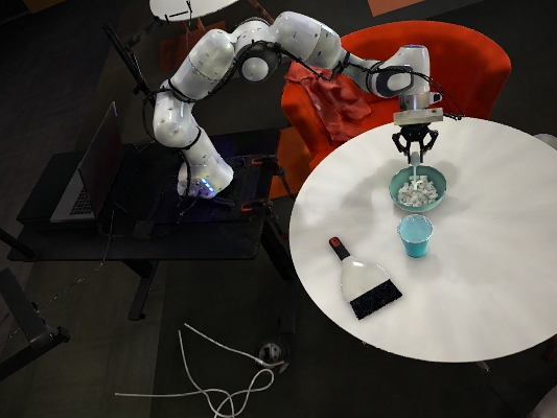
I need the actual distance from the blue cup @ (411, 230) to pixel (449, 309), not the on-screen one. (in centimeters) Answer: Around 25 cm, point to point.
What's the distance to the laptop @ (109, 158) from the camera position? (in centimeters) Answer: Roughly 149 cm from the viewpoint.
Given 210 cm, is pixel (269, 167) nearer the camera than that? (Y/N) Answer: Y
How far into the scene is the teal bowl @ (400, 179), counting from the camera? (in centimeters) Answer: Around 139 cm.
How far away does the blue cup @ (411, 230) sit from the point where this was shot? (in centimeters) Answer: That's 124 cm.
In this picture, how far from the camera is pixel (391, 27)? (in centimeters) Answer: The camera is 193 cm from pixel (391, 27).
